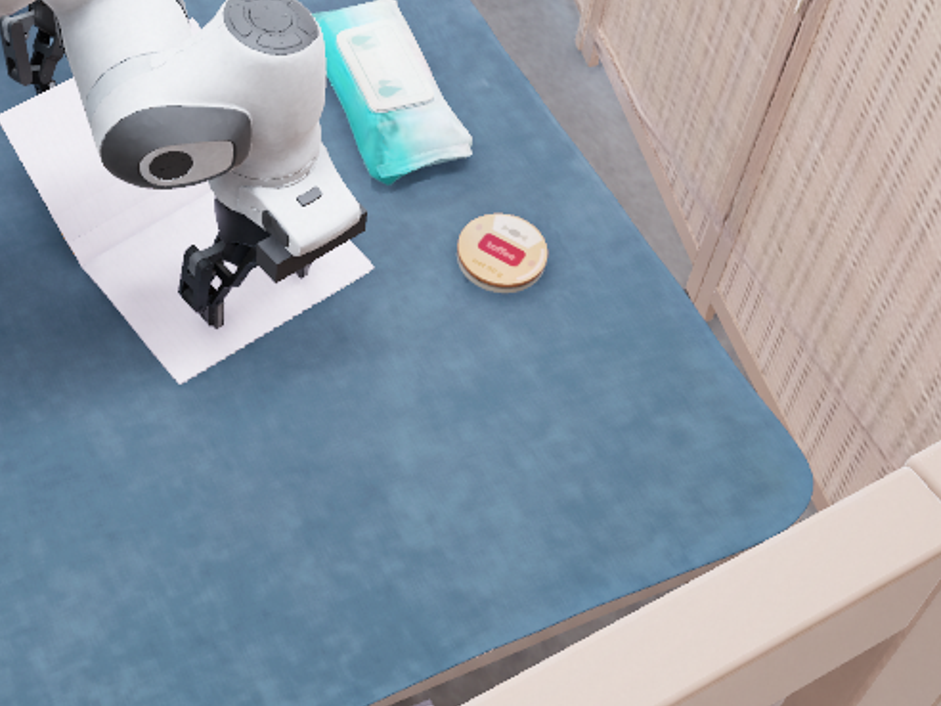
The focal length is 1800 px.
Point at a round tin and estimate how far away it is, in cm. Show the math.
Pixel: (523, 249)
Edges: (457, 250), (546, 250)
Span in pixels = 546 - 457 = 89 px
Physical span ≈ 7.9 cm
Depth = focal length · physical span / span in pixels = 1800 · 7.9 / 89 = 159.8 cm
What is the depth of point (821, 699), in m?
0.358
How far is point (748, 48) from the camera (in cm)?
218.5
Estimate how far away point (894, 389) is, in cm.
199.6
